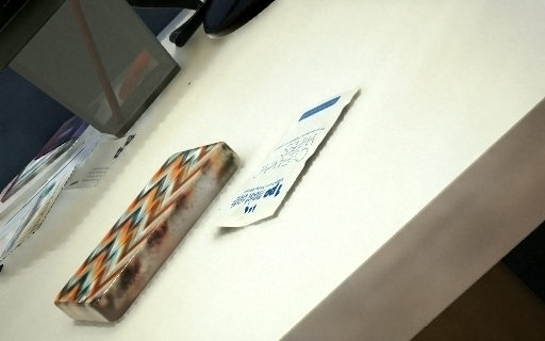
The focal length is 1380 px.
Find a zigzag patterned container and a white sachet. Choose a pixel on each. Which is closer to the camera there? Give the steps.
Zigzag patterned container: at (207, 173), depth ≈ 67.5 cm
White sachet: at (271, 189), depth ≈ 60.6 cm
Comparison: 60.6 < 67.5
Answer: white sachet
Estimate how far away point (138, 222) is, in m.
0.70
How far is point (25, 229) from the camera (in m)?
1.02
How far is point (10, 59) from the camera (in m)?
0.85
